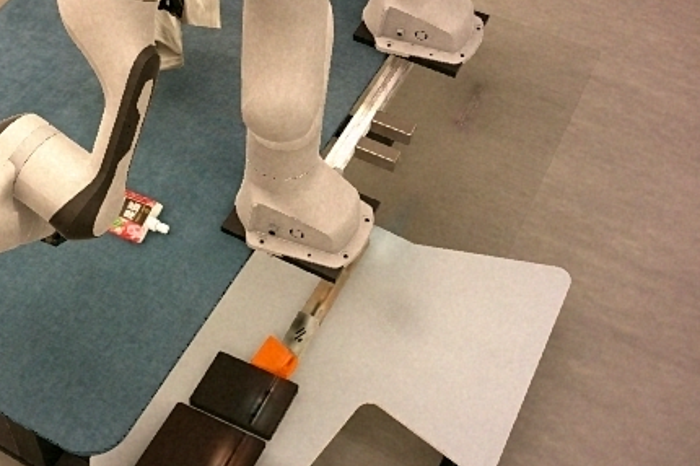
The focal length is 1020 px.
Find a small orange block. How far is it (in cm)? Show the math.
Location: (272, 357)
Opposite edges: (260, 348), (292, 372)
Size in pixels = sqrt((292 - 260)^2 + (372 - 348)^2) = 40 px
Physical size ≈ 8.2 cm
Distance from the camera = focal length * physical size / size in pixels = 1020 * 8.2 / 40 = 209.1 cm
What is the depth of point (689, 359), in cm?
231.8
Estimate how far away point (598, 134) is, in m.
2.735
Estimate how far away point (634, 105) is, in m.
2.798
